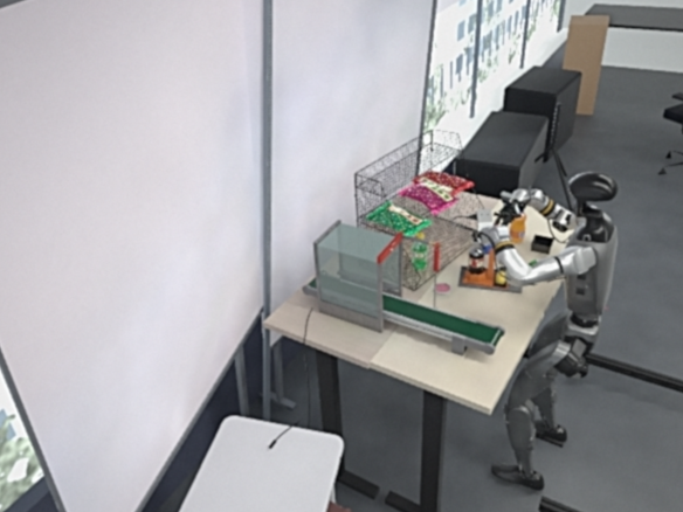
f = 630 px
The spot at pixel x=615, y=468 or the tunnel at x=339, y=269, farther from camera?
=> spot at pixel x=615, y=468
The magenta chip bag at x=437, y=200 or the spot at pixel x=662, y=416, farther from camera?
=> spot at pixel x=662, y=416
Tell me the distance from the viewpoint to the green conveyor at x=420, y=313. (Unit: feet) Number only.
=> 6.9
